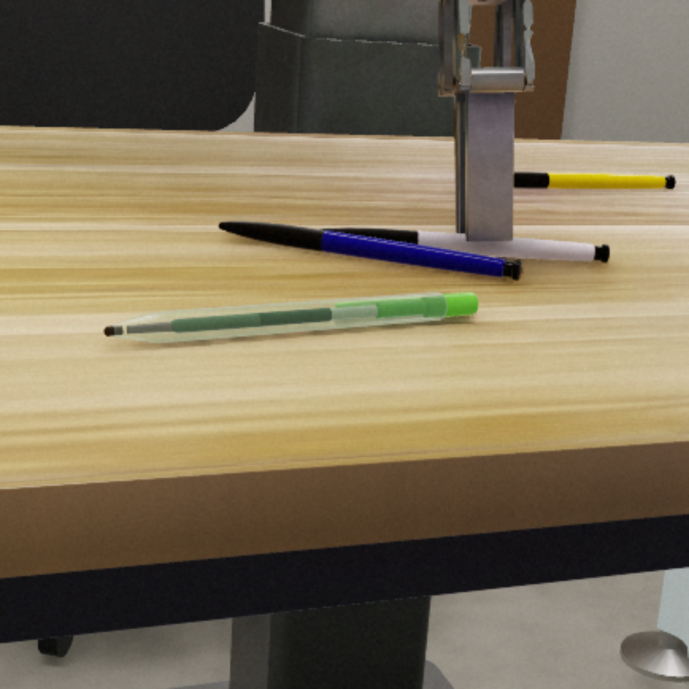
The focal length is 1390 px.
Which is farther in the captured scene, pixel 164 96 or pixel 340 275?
pixel 164 96

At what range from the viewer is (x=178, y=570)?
0.41 metres

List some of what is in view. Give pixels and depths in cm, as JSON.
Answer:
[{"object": "blue pen", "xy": [296, 232], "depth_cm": 62.9}, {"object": "green ballpoint pen", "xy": [426, 304], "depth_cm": 52.3}, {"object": "yellow pen", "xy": [558, 180], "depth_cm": 83.1}]

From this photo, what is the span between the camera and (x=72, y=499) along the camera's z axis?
360mm

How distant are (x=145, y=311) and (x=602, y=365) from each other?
168mm

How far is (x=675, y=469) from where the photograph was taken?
42.1cm

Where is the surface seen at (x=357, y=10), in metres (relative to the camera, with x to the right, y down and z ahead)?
(0.011, -0.271, 1.135)

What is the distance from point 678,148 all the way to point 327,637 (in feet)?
1.83

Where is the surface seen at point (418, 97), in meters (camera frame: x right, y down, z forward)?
(0.062, -0.206, 1.164)

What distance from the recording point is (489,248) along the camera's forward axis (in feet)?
2.10

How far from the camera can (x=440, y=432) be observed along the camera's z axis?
41.3cm

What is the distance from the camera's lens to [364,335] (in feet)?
1.66

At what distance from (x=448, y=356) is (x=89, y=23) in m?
1.62

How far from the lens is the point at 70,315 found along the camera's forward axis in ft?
1.66

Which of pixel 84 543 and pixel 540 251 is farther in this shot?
pixel 540 251

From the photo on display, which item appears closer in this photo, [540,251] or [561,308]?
[561,308]

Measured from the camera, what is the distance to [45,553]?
1.189 ft
